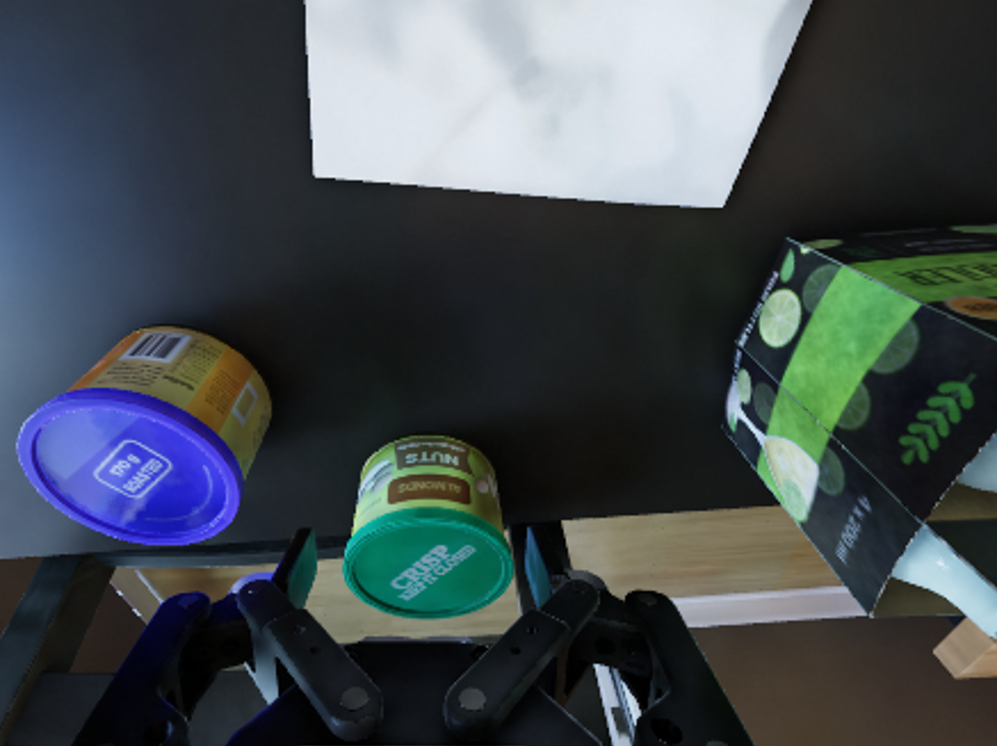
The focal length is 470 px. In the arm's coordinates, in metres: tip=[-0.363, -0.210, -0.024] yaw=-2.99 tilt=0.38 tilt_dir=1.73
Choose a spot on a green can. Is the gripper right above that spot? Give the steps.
Green can: at (466, 477)
Going straight down, the gripper lands at: (423, 423)
Offset right in the image ≈ 0.024 m
Offset up in the image ≈ -0.011 m
Image right, in the arm's axes = (cos(yaw), sin(yaw)) = (cos(-2.99), sin(-2.99)) = (-0.989, -0.151)
Image up, in the arm's axes = (-sin(yaw), cos(yaw)) = (0.151, -0.989)
Move = offset right × image right + offset up × image up = 0.024 × (-0.989, -0.151) + (-0.011) × (0.151, -0.989) = (-0.025, 0.007) m
Target = tip + move = (-0.363, -0.210) + (-0.025, 0.007) = (-0.388, -0.203) m
Distance to move = √((-0.025)² + 0.007²) = 0.026 m
Lined up (within 0.02 m)? 0.026 ≥ 0.02, so no
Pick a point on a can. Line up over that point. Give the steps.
Can: at (197, 382)
Going straight down, the gripper lands at: (423, 423)
Offset right in the image ≈ -0.096 m
Offset up in the image ≈ 0.054 m
Image right, in the arm's axes = (cos(yaw), sin(yaw)) = (cos(-2.99), sin(-2.99)) = (-0.989, -0.151)
Image up, in the arm's axes = (-sin(yaw), cos(yaw)) = (0.151, -0.989)
Move = offset right × image right + offset up × image up = -0.096 × (-0.989, -0.151) + 0.054 × (0.151, -0.989) = (0.103, -0.039) m
Target = tip + move = (-0.363, -0.210) + (0.103, -0.039) = (-0.260, -0.249) m
Distance to move = √(0.103² + (-0.039)²) = 0.110 m
Already lined up (within 0.02 m)? 0.110 ≥ 0.02, so no
